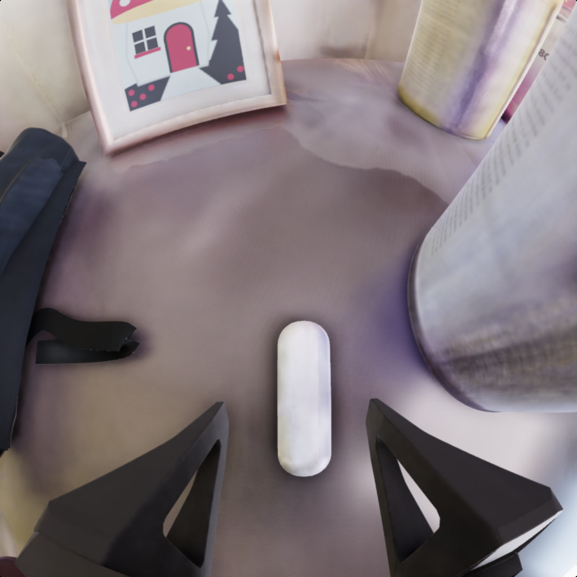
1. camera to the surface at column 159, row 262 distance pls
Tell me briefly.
148mm from the camera.
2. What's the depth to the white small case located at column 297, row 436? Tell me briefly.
Looks like 103mm.
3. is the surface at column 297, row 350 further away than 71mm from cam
yep
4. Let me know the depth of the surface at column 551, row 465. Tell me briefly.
Roughly 99mm from the viewpoint.
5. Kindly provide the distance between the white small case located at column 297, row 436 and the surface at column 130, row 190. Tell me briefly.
Roughly 185mm.
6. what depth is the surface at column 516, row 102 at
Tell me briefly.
Looks like 172mm.
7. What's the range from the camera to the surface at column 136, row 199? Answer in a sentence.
That's 164mm.
